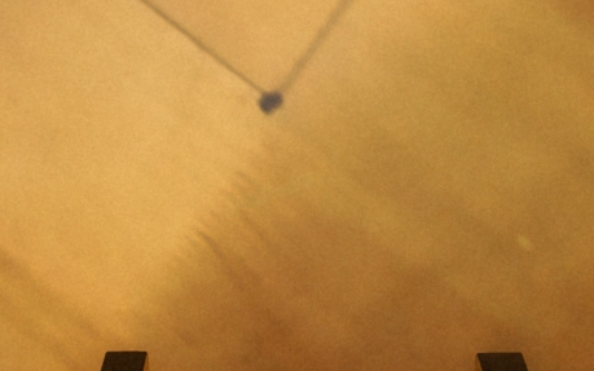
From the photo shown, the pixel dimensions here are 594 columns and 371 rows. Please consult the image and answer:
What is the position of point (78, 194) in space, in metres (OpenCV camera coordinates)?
(-0.056, 0.002, 0.316)

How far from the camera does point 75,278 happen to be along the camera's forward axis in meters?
0.32

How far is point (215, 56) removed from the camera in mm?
301

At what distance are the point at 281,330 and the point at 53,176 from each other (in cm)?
7.0

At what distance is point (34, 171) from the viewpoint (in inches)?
12.48

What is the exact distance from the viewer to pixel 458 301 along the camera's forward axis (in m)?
0.30

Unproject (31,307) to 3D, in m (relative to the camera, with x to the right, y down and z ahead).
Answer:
(-0.070, 0.032, 0.327)

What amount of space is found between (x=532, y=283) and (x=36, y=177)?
12.8cm

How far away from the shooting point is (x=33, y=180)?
1.042 ft

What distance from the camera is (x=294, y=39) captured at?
0.30m

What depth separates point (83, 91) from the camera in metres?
0.31

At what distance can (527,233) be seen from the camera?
0.30 meters

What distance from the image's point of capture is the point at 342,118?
29.9cm

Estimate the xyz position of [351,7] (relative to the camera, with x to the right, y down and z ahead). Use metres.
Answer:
(0.013, -0.042, 0.292)
